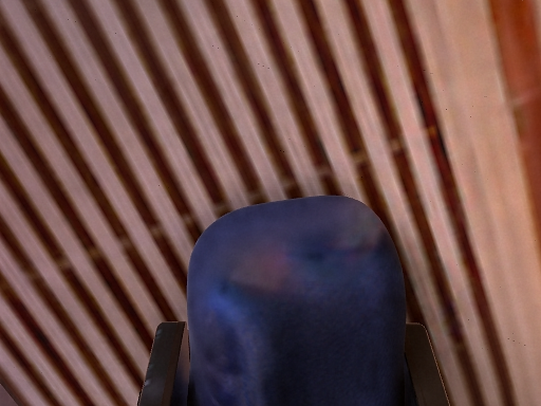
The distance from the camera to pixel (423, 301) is 16.0 cm.
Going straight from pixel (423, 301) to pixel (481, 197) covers 3.1 cm.
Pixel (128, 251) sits 15.2 cm from the camera.
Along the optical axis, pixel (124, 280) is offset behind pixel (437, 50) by 2.7 cm.
